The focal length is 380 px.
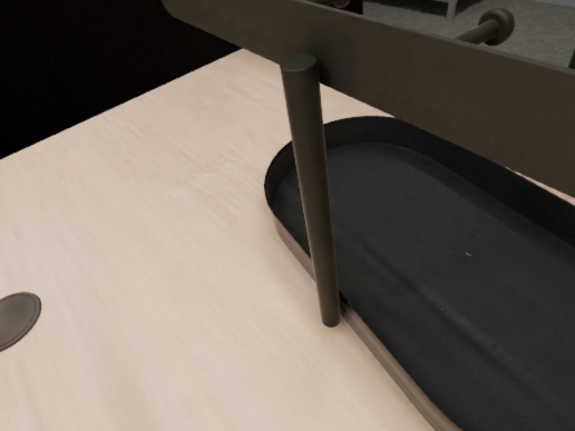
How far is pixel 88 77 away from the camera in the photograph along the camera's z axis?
1.30 m

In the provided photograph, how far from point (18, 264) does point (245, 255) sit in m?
0.19

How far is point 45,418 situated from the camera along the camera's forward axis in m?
0.23

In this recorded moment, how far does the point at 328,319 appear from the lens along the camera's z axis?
228mm

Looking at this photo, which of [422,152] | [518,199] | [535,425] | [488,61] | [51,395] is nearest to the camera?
[488,61]

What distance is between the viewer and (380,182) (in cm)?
32.0

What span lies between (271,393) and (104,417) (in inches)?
3.83

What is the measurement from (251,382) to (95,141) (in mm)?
351

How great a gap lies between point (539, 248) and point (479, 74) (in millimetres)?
219

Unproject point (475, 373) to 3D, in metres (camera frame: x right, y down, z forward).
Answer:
(0.102, 0.085, 0.203)

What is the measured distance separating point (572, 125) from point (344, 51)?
6.3 cm

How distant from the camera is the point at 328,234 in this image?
17.5 centimetres

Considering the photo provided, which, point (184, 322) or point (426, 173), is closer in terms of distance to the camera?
point (184, 322)

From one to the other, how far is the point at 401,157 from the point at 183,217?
200 mm

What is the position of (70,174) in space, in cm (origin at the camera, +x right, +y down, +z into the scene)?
(-22.7, -4.3, 40.4)

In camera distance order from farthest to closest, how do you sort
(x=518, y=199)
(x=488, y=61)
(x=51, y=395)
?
(x=518, y=199)
(x=51, y=395)
(x=488, y=61)

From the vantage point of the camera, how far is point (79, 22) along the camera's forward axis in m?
1.23

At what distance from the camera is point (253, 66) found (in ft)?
1.73

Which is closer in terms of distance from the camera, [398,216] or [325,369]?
[325,369]

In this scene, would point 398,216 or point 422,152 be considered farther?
point 422,152

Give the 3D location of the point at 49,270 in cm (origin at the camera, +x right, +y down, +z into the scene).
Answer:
(-19.1, 4.4, 31.0)

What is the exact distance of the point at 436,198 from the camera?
11.69 inches

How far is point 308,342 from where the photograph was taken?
23.2cm
